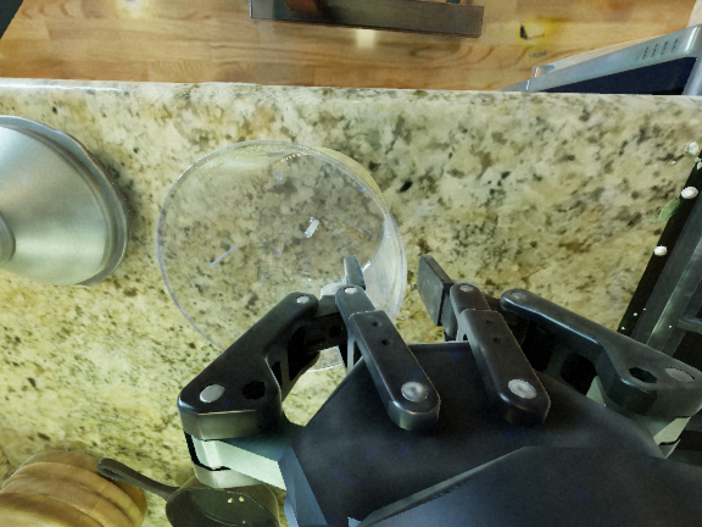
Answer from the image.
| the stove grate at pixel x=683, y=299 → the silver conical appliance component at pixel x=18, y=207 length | 48.1 centimetres |
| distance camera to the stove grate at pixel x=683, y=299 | 23.4 centimetres |
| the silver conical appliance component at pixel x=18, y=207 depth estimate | 20.7 centimetres |
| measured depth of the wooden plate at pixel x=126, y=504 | 42.2 centimetres |
